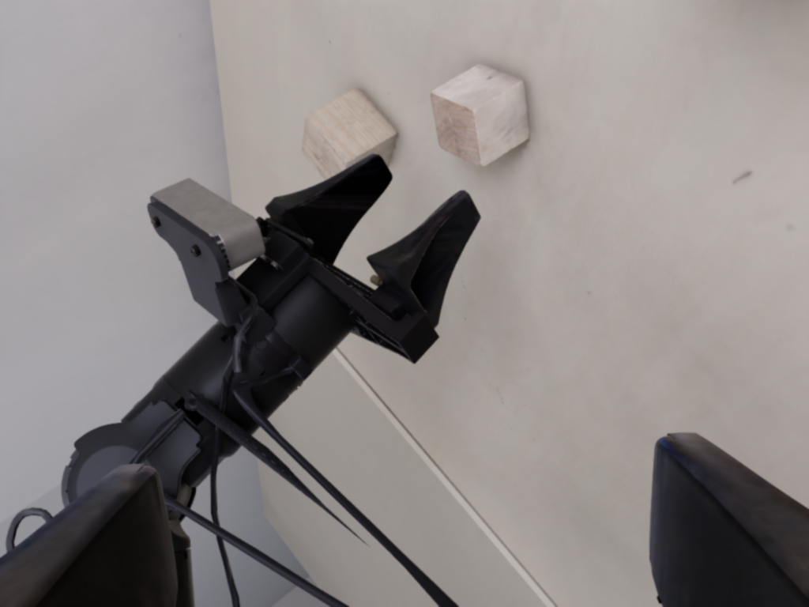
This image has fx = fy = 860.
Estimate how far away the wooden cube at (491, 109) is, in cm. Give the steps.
Physical span ≈ 5.9 cm
Edges: (438, 139), (525, 90)
Span in the image = √((525 - 438)² + (139 - 90)²) = 100 px
Distance from the camera = focal length × physical span / span in the image = 860 × 5.9 / 100 = 50.7 cm
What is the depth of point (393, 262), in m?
0.434
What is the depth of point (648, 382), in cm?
55.6
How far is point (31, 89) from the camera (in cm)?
71.9
